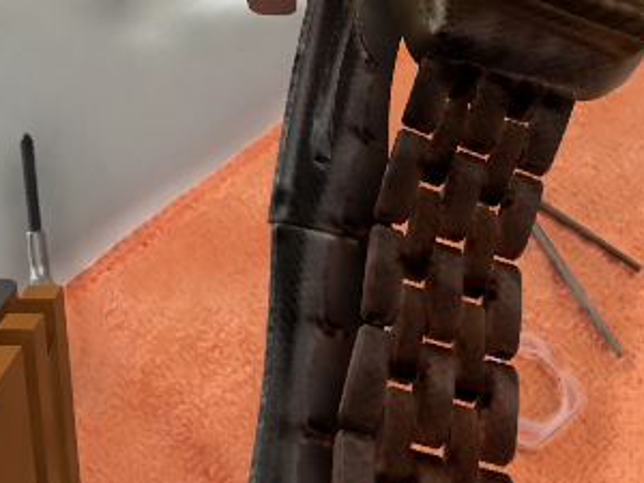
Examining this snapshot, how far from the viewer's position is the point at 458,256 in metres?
0.082

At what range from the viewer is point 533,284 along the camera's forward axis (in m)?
0.281

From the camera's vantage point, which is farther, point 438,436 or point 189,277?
point 189,277

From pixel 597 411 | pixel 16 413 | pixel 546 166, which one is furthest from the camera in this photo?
pixel 597 411

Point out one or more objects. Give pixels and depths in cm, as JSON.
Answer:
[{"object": "small screwdriver", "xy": [35, 230], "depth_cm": 28.5}, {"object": "white plastic ring", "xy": [533, 430], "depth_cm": 26.8}, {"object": "hex key", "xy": [584, 299], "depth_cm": 27.6}]

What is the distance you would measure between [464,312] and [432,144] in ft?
0.043

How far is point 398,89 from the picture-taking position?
0.297 m

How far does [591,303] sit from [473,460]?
0.683 ft

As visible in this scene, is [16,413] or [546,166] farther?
[546,166]

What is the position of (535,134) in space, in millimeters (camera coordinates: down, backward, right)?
(-8, -87, 16)

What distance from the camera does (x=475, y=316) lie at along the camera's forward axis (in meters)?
0.080

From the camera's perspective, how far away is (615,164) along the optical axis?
289 mm

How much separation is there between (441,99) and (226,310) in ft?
0.659

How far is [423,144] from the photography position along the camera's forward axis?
0.280 ft

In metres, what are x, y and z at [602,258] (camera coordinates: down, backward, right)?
(0.004, -0.282, 0.067)

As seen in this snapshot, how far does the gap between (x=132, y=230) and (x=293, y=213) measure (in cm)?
21.2

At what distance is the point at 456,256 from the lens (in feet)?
0.268

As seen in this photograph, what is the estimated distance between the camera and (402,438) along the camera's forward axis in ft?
0.243
